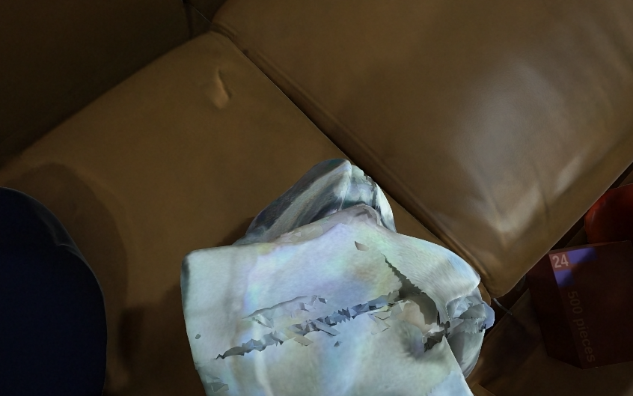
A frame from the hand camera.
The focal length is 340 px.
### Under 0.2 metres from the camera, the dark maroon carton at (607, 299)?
No

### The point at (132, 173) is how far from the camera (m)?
0.373 metres

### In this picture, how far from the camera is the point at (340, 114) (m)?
0.400 metres

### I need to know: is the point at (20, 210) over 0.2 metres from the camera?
Yes

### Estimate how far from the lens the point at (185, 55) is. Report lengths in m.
0.420 metres

